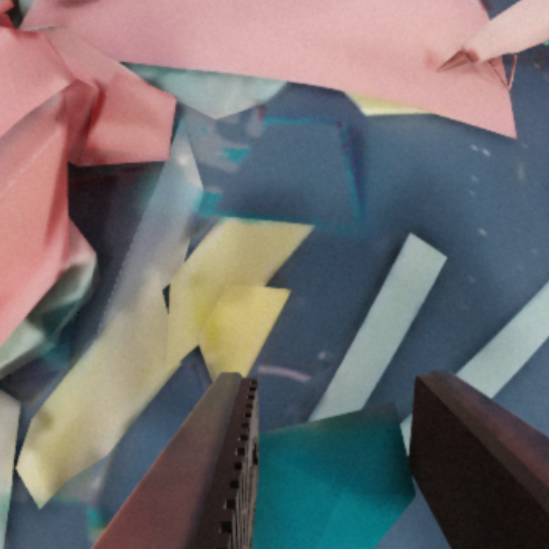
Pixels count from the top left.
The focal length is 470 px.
Q: Need the left-right offset of the yellow paper scrap at <224, 338> wrt the fingertips.
A: 32 mm to the left
Q: need to line the fingers up with the light blue paper strip at <382, 323>, which way, left or right?
A: right
Q: What's the approach distance from the fingertips to the yellow paper scrap at <224, 338>?
A: approx. 86 mm
